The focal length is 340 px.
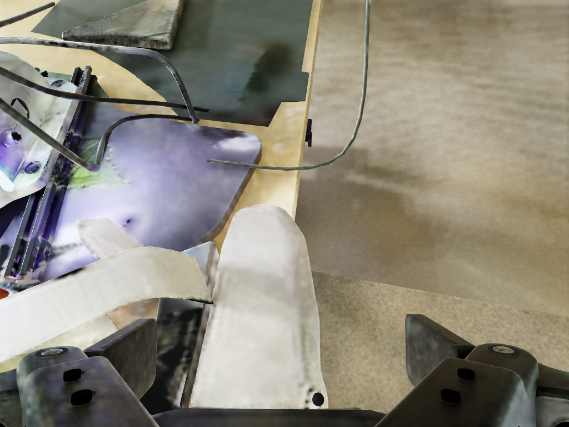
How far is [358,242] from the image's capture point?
115.4cm

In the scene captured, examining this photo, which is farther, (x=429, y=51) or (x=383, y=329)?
(x=429, y=51)

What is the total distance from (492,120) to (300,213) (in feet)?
2.965

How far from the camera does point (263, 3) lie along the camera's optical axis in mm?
575

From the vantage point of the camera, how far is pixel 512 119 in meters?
1.415

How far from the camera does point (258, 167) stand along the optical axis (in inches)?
14.16

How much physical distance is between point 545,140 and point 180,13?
141.7cm

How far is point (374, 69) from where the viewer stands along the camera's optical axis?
1.666 m

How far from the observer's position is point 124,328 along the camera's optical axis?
0.104 metres

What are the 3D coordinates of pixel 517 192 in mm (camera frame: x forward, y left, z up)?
(1219, -822, 74)

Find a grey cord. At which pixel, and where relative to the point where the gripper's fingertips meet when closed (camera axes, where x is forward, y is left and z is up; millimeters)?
(11,21), offset (328, 362, 304)

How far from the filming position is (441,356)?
0.091 meters

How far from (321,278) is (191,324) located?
3.002ft

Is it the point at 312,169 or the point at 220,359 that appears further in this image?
the point at 312,169

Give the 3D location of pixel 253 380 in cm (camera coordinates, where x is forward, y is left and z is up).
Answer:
(18.2, 1.7, -8.8)

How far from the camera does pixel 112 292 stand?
17.1 cm

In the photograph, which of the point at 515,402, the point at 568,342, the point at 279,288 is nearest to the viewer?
the point at 515,402

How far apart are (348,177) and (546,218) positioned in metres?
0.670
